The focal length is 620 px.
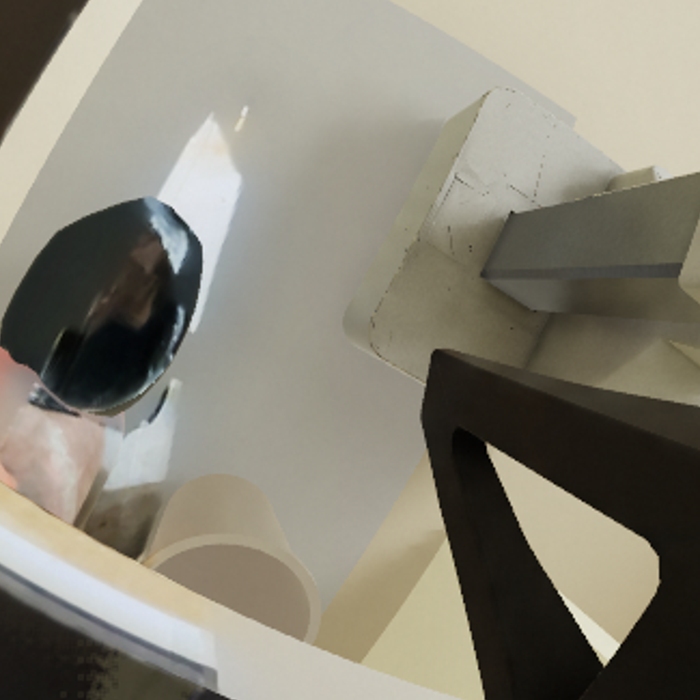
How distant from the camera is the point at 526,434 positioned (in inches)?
2.87

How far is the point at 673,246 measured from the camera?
0.551 m

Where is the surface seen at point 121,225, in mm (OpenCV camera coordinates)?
(-251, -135, 641)

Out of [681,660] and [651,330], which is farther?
[651,330]

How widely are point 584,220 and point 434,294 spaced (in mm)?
287

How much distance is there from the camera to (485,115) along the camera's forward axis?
951mm

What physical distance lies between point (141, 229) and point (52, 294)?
0.128 meters

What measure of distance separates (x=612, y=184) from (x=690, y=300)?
1.626 feet

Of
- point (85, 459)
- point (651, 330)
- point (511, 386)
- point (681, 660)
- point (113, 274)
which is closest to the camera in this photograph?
point (681, 660)

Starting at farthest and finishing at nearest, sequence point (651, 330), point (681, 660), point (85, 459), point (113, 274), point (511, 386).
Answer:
point (651, 330) → point (85, 459) → point (113, 274) → point (511, 386) → point (681, 660)

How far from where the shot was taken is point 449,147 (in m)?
1.016

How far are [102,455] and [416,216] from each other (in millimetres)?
609

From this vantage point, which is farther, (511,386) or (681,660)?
(511,386)

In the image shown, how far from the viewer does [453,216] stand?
3.135ft

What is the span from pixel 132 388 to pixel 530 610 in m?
0.671

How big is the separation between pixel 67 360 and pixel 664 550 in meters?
0.692

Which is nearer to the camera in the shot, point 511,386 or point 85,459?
point 511,386

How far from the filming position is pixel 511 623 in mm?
79

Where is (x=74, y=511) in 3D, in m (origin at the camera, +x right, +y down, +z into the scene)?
(-0.334, 0.216, 0.713)

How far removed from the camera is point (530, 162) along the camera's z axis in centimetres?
97.7

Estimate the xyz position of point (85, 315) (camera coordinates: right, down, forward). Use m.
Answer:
(-0.290, -0.033, 0.639)

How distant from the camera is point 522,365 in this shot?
101.1 centimetres

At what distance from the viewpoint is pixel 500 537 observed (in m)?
0.087
